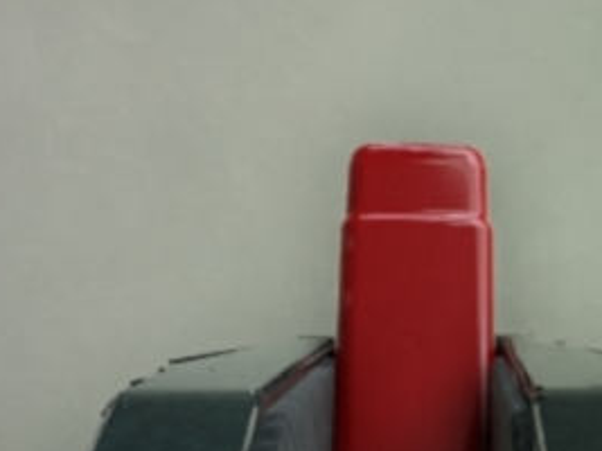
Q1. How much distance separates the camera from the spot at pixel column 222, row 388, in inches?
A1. 2.7 in.

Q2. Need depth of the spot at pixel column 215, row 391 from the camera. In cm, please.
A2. 6.7 cm.

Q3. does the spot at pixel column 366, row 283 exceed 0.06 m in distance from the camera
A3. Yes.

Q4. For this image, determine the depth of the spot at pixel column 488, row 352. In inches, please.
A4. 3.4 in.

